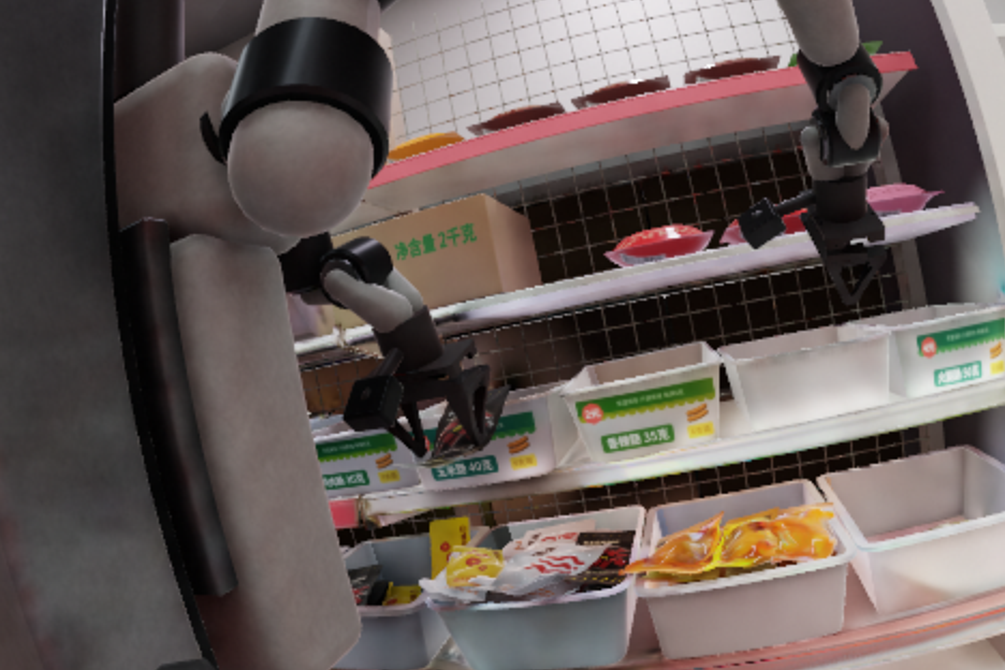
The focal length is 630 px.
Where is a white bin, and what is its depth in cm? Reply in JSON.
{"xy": [608, 421], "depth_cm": 75.9}
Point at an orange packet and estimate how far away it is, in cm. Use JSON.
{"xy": [804, 546], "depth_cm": 69.4}
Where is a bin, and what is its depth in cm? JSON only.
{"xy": [479, 632], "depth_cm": 74.0}
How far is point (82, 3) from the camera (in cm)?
25.9
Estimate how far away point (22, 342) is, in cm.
22.3
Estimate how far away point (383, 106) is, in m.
0.312
